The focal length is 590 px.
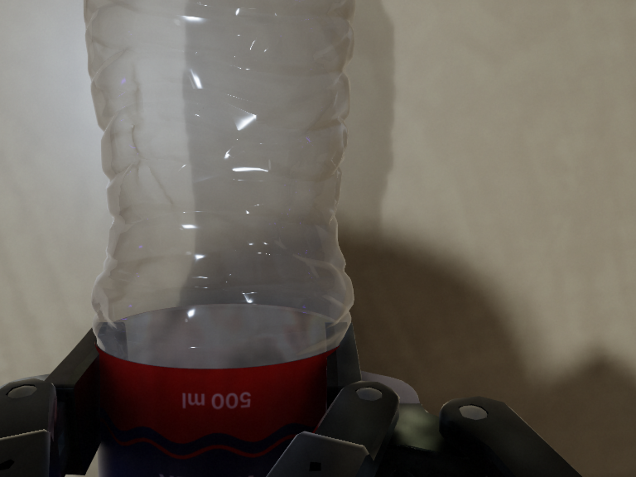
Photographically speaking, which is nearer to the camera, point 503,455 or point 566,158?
point 503,455

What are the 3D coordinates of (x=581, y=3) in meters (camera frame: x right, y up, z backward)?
(0.086, 0.077, -0.194)

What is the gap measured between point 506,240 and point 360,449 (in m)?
0.128

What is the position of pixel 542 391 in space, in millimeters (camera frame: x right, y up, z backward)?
(77, -52, -203)

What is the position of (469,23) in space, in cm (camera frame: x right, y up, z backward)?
(5.0, 7.1, -19.4)

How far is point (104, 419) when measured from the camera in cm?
13.4

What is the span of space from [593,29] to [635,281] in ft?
0.279

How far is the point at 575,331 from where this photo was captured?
202mm

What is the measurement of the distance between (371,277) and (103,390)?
9.7cm

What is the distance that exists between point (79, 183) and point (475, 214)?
134 mm

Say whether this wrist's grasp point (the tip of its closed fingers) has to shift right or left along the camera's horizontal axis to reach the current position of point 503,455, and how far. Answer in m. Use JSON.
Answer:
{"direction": "right", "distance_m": 0.055}

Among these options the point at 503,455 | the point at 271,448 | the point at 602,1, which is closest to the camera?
the point at 503,455

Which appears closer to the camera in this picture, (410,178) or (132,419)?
(132,419)

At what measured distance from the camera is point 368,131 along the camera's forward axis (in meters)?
0.196

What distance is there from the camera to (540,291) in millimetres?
201

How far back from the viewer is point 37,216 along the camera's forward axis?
197 millimetres

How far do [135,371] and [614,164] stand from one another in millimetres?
165

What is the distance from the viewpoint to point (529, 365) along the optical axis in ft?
0.664

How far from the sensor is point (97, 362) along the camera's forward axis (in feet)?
0.438

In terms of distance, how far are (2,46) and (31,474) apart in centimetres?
16.1

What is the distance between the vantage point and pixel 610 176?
198 millimetres

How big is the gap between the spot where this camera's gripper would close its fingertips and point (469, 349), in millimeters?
87

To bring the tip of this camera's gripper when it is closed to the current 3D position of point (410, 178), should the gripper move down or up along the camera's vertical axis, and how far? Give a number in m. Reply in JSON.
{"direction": "up", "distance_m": 0.051}

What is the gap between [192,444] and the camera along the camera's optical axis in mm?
123

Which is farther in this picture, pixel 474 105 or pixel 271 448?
pixel 474 105

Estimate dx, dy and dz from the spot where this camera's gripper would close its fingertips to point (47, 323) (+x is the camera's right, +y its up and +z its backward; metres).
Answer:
(-0.068, 0.002, -0.038)

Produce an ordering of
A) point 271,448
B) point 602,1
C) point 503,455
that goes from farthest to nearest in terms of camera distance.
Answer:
point 602,1 > point 271,448 > point 503,455
